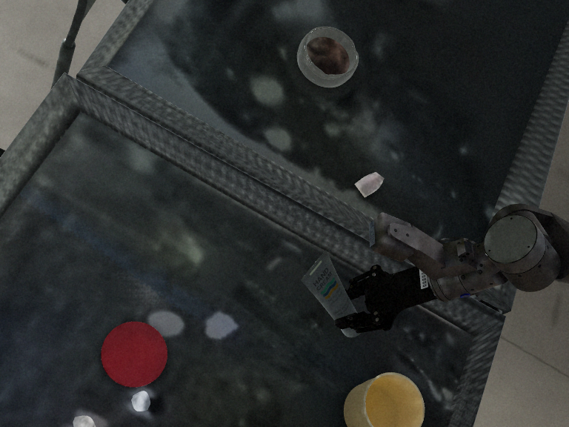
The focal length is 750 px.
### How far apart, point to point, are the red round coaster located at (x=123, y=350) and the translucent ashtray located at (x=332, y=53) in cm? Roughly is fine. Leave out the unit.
61

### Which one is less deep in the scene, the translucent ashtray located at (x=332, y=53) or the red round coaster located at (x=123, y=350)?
red round coaster

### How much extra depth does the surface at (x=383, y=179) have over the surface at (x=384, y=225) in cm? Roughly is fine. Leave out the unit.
37

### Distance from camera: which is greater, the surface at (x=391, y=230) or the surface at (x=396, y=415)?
surface at (x=396, y=415)

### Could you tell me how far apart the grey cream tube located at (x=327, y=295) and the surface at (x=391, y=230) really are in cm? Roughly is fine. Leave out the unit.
16

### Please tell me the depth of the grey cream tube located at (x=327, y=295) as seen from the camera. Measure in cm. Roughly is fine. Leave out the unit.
99

